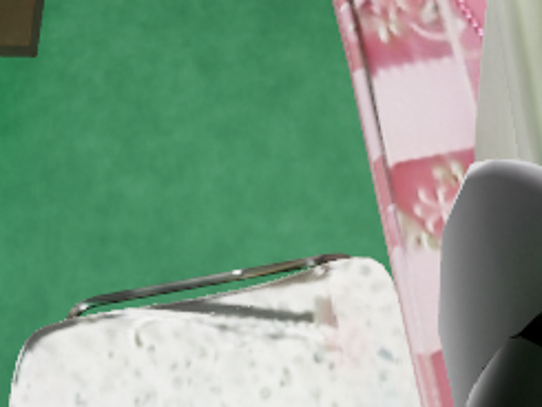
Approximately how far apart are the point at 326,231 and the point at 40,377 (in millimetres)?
797

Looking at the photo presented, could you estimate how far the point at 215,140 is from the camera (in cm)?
155.6

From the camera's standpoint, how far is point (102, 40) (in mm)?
1651

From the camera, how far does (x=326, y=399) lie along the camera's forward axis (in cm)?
70.0

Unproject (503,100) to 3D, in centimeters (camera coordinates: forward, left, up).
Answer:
(53.5, -12.7, 5.6)

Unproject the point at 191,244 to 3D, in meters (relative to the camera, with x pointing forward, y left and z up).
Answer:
(1.495, 0.122, -0.063)

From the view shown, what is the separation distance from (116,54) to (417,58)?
0.976 metres

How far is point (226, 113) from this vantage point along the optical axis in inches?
61.86

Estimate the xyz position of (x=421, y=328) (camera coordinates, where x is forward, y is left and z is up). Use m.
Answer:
(0.654, -0.101, -0.084)

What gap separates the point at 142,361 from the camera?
72.4 cm

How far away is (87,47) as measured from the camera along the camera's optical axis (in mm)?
1650

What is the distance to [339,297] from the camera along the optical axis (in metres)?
0.728

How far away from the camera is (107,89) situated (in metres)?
1.615

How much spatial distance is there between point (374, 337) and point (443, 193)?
0.117 meters

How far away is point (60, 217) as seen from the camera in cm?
153.9
